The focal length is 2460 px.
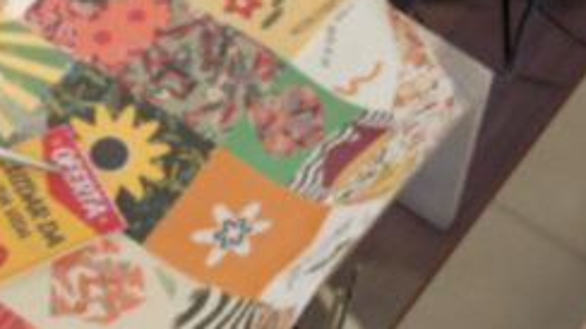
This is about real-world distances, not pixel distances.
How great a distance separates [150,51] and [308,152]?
0.559ft

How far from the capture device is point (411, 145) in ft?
6.81

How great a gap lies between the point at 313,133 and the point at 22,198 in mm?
257

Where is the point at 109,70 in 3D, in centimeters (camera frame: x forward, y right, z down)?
(214.0, -16.0, -8.1)

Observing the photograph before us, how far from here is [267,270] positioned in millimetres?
2035

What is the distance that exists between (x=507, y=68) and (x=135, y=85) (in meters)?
0.40

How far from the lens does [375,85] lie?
7.070 feet

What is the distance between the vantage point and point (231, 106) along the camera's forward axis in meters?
2.13

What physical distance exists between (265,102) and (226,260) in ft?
0.54

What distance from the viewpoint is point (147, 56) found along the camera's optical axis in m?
2.15

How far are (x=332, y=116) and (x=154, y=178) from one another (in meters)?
0.17

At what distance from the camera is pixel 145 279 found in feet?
6.68

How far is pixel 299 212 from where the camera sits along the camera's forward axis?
2072 mm

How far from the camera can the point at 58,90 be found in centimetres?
212.6

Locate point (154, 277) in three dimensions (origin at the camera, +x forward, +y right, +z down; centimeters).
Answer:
(203.8, -11.4, 9.4)

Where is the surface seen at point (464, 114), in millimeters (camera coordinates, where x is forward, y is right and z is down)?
(2167, 151, -44)

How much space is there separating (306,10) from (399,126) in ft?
0.50

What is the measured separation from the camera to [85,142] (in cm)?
210.1
